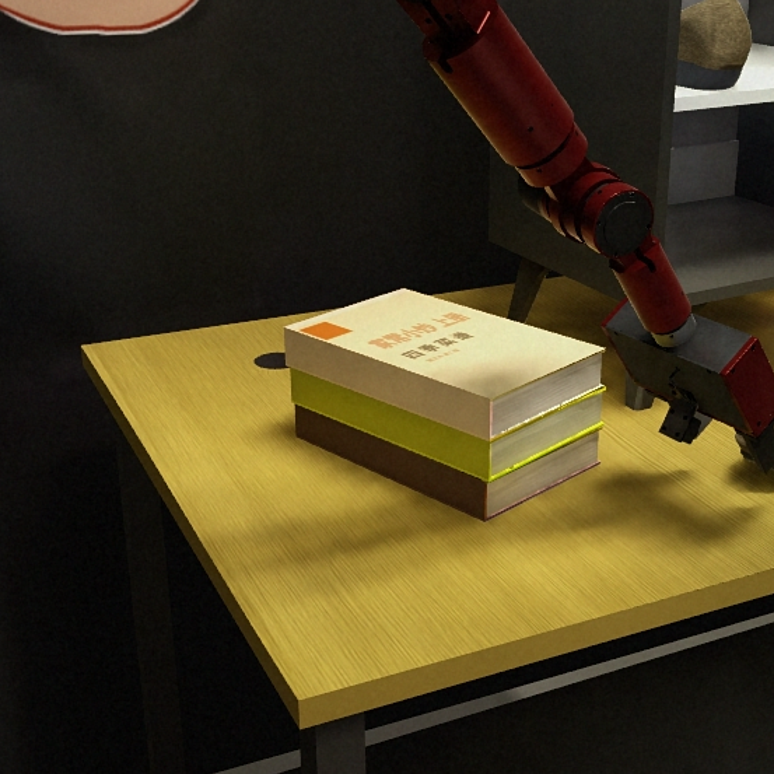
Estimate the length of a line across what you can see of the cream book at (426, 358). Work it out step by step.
Real size ≈ 28.2 cm
Edges: (302, 321), (572, 402)
Apparent size = √((572 − 302)² + (402 − 321)²) = 282 px
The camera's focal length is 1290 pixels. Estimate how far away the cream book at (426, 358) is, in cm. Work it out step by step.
Depth = focal length × real size / apparent size = 1290 × 28.2 / 282 = 129.0 cm
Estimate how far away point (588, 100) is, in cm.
133.8
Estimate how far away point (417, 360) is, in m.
1.19
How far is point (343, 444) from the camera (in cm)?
126.2
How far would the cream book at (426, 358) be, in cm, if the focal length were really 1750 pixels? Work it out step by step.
Depth = focal length × real size / apparent size = 1750 × 28.2 / 282 = 175.0 cm
